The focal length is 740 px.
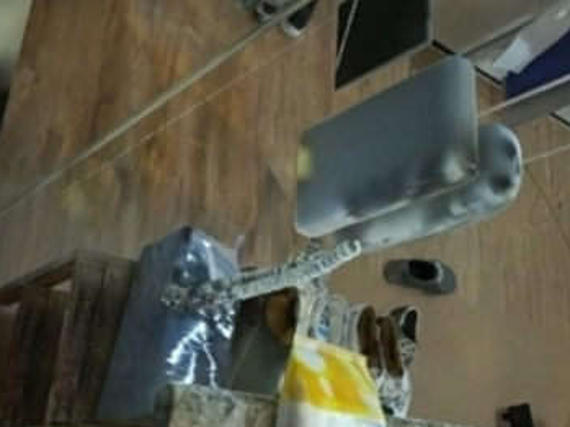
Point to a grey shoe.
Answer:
[400, 277]

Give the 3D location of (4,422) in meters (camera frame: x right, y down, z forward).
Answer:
(-0.464, 0.345, 1.270)

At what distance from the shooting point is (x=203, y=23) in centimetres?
203.2

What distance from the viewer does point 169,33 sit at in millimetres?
1951

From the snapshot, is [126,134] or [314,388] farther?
[126,134]

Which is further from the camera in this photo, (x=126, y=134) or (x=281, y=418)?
(x=126, y=134)

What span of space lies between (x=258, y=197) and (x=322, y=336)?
662 mm

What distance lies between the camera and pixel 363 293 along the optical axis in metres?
2.16

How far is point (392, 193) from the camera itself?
565mm

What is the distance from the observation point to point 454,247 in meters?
2.47

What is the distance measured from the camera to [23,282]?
135.2cm

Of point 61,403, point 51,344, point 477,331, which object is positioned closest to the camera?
point 61,403

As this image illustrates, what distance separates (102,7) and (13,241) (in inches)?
25.03

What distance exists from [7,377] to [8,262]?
1.100ft

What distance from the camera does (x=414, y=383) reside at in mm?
2199

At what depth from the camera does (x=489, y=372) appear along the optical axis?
7.961ft

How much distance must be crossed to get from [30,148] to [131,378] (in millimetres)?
760

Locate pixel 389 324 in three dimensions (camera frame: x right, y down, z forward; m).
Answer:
(0.211, 0.224, 1.501)
